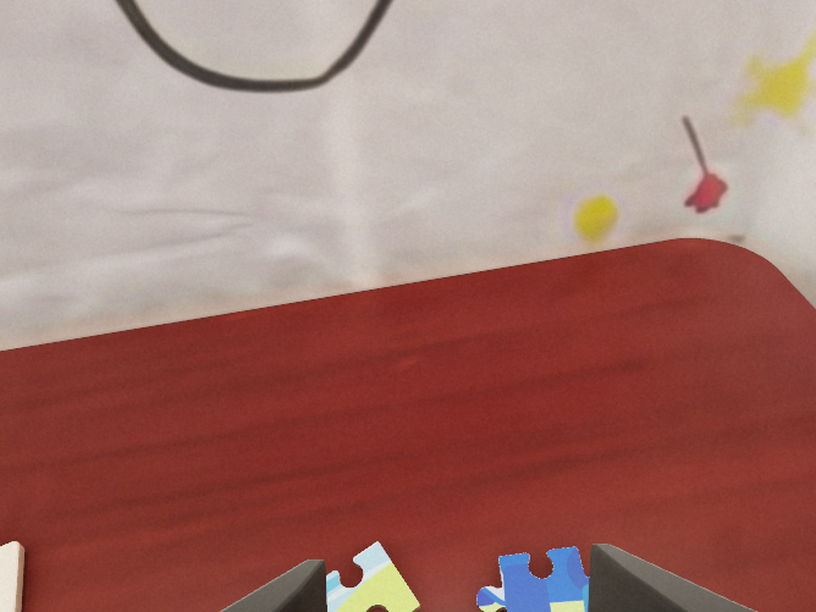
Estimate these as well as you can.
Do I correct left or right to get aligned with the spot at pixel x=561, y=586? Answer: right
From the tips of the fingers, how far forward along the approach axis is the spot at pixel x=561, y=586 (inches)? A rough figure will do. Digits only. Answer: 4
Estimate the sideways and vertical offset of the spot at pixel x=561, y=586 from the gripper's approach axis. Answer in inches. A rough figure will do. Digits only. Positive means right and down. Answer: [2, 3]
